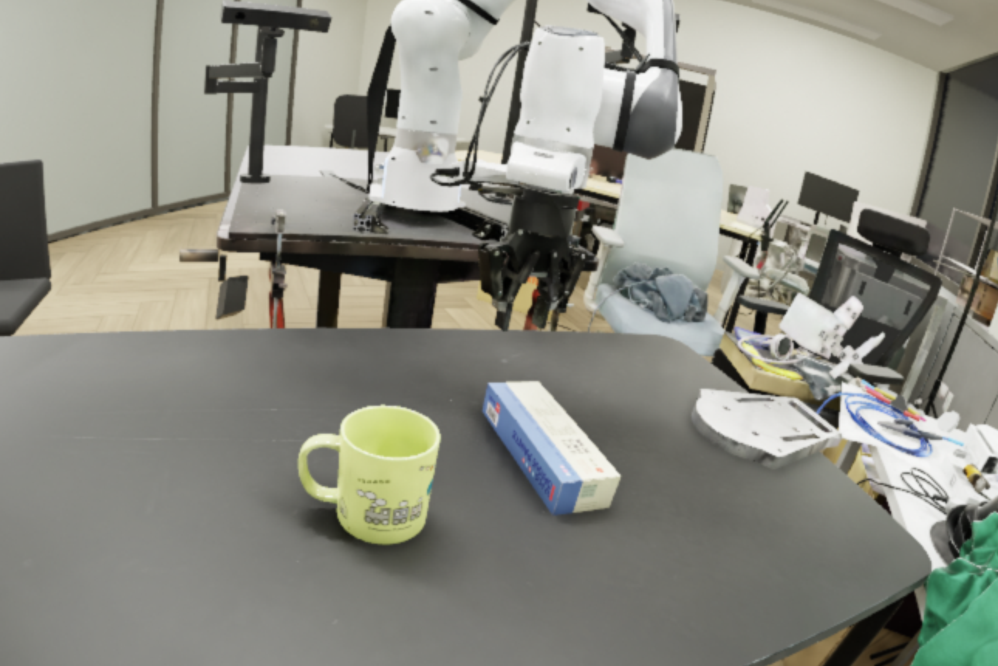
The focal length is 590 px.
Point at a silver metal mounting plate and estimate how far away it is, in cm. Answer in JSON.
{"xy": [768, 420], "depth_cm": 77.4}
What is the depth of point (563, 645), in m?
0.429
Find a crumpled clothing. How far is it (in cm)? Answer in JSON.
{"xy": [664, 287], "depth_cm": 201.1}
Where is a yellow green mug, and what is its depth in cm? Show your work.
Pixel: (381, 493)
Edges: (298, 459), (431, 483)
Size in pixels = √((431 − 298)² + (483 − 459)²) = 135 px
Actual size ≈ 11.8 cm
Depth = focal length × actual size ÷ size in pixels = 590 × 11.8 ÷ 135 = 51.6 cm
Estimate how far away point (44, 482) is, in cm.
51.2
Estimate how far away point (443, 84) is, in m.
0.904
